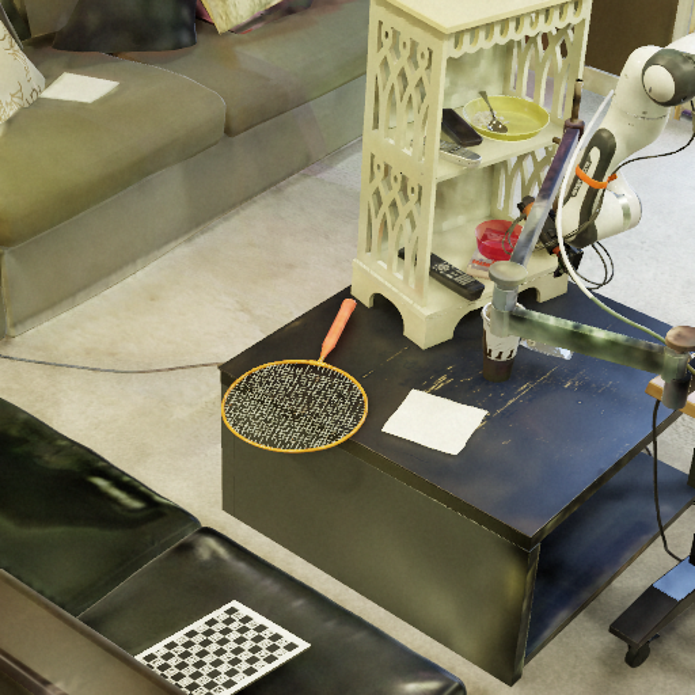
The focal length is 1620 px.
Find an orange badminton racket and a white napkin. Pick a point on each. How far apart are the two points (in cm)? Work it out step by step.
Orange badminton racket: at (342, 319), depth ≈ 350.9 cm
White napkin: at (430, 425), depth ≈ 325.4 cm
Offset in the image plane ≈ 28.1 cm
Depth offset = 350.9 - 325.4 = 25.5 cm
Straight-line distance = √(offset in the image plane² + depth offset²) = √(28.1² + 25.5²) = 37.9 cm
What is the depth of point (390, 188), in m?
3.541
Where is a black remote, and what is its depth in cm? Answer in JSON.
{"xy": [449, 277], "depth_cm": 349.9}
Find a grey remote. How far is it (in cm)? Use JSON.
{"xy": [449, 154], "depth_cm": 331.9}
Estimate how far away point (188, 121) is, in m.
4.338
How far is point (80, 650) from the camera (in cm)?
220.9
